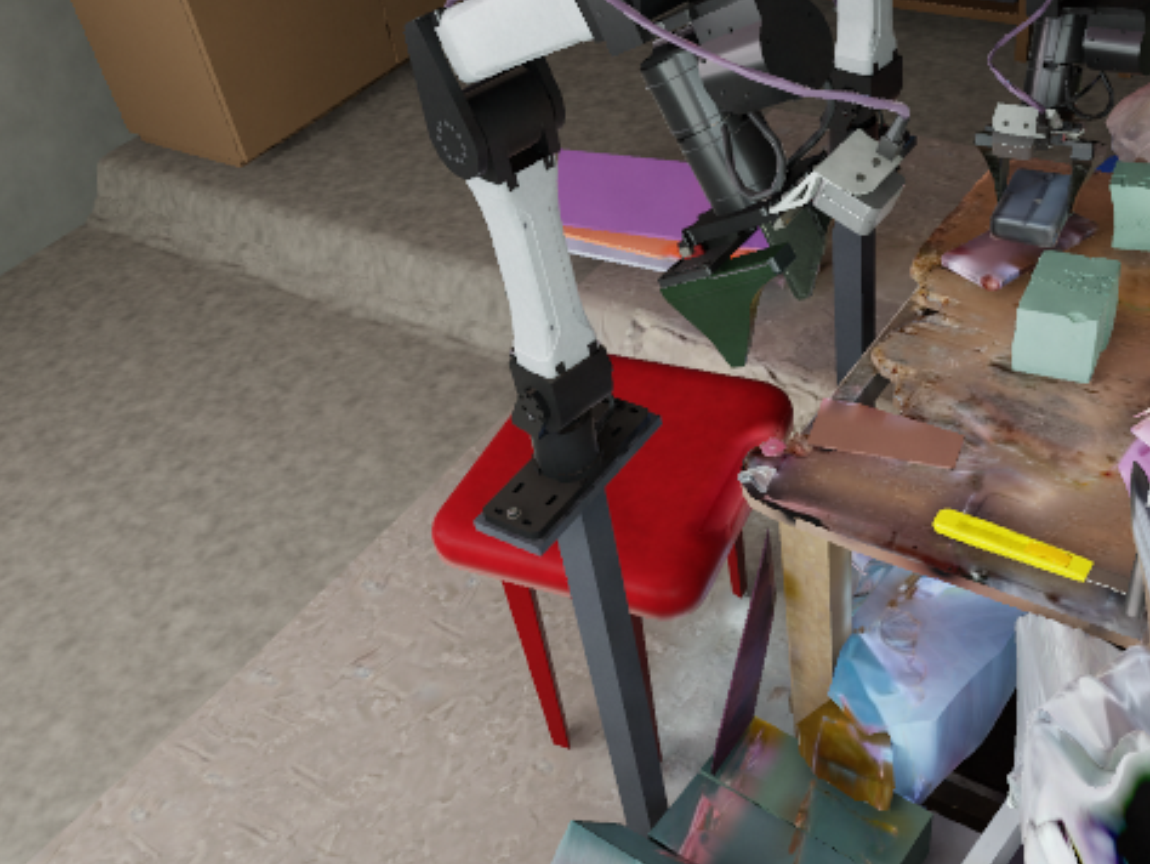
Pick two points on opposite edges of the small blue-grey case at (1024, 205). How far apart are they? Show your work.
Actual span ≈ 7.5 cm
Edge pixels: (998, 201), (1067, 212)
Apparent span = √((1067 - 998)² + (212 - 201)²) = 70 px
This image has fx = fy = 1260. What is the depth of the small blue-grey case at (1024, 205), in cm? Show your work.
Depth = focal length · actual span / apparent span = 1260 · 7.5 / 70 = 135.0 cm
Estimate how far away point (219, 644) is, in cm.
210.9
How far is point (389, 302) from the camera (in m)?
2.768
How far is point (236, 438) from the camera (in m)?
2.514
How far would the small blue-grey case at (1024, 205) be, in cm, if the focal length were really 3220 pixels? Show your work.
Depth = focal length · actual span / apparent span = 3220 · 7.5 / 70 = 345.0 cm
